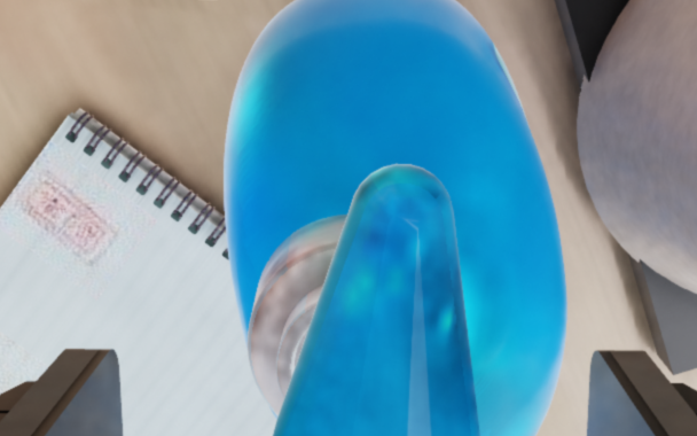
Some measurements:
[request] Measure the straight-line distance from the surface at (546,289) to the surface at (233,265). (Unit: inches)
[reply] 2.5 in
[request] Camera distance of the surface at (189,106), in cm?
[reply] 39.6 cm
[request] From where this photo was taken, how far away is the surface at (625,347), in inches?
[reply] 16.2 in
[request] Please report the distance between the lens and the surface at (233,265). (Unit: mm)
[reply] 203 mm
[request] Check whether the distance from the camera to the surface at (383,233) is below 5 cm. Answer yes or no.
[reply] No
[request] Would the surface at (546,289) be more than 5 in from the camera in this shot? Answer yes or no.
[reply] Yes
